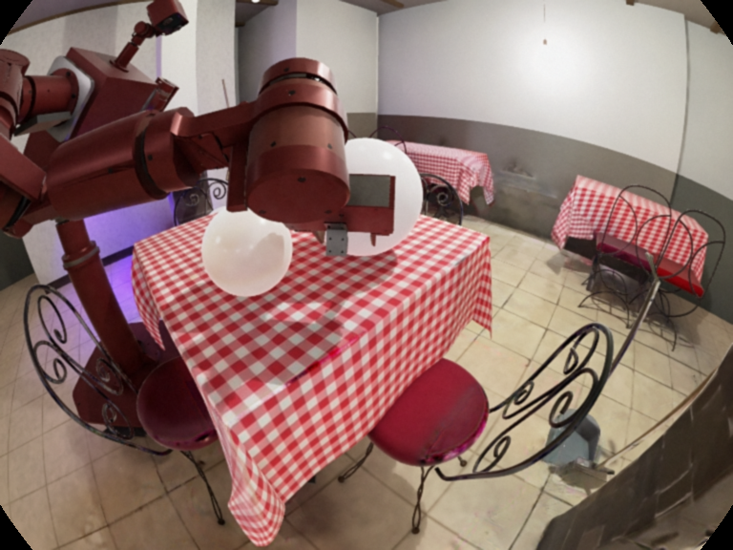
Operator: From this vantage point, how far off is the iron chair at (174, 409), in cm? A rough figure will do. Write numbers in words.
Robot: Fifty-two centimetres
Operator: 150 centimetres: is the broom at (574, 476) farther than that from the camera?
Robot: No
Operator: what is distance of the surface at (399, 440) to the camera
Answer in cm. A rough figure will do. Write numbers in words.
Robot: Fifty centimetres
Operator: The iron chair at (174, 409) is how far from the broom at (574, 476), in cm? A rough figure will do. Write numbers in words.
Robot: One hundred nineteen centimetres
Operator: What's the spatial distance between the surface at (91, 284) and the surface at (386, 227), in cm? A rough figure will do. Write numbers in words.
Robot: Ninety-one centimetres
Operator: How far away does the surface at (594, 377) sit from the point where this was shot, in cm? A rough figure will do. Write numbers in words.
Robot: Twenty-eight centimetres
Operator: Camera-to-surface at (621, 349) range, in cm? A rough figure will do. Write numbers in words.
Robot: Sixty-nine centimetres
